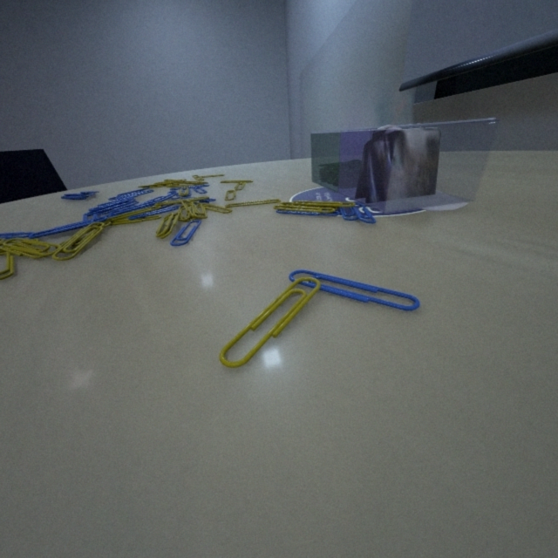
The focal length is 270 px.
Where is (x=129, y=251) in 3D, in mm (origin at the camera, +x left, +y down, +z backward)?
(88, -16, -156)

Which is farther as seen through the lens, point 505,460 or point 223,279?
point 223,279

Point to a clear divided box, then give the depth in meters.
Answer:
(409, 178), 0.174 meters

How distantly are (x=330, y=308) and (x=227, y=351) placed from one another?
38 millimetres

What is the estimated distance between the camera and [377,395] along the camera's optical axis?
0.061m

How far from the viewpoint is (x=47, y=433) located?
0.059 meters

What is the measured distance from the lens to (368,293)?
9.9cm

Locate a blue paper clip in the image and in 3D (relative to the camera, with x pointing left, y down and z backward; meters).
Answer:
[82,224], at (0.145, -0.040, -0.196)

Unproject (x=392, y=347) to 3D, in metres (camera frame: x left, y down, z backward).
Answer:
(-0.032, 0.019, -0.074)

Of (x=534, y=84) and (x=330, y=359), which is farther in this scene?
(x=534, y=84)

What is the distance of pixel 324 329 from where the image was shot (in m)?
0.083

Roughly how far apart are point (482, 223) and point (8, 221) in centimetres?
38.4

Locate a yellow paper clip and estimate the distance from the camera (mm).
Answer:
(268, 309), 90 mm

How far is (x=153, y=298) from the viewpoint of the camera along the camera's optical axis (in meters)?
0.107

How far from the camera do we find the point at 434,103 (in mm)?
828

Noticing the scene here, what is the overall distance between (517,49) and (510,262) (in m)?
0.697

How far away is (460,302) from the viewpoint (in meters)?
0.091

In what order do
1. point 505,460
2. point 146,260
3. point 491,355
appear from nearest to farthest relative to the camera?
point 505,460
point 491,355
point 146,260

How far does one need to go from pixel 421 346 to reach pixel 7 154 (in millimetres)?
1569

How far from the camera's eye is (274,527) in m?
0.042
